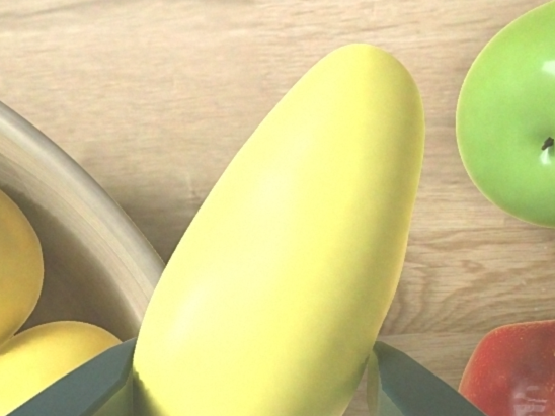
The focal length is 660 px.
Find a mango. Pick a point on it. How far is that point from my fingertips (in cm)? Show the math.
Where the fingertips would meet: pixel (259, 363), depth ≈ 16.8 cm
Mango: pixel (258, 327), depth ≈ 13.0 cm
Ahead = object depth − fingertip depth = 13.0 − 16.8 = -3.8 cm
Right of the fingertips ≈ 0.1 cm
Down from the fingertips ≈ -1.1 cm
Total distance = √(ahead² + right² + down²) = √((-3.8)² + 0.1² + (-1.1)²) = 4.0 cm
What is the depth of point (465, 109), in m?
0.237
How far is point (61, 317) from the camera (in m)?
0.314
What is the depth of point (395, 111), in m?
0.138
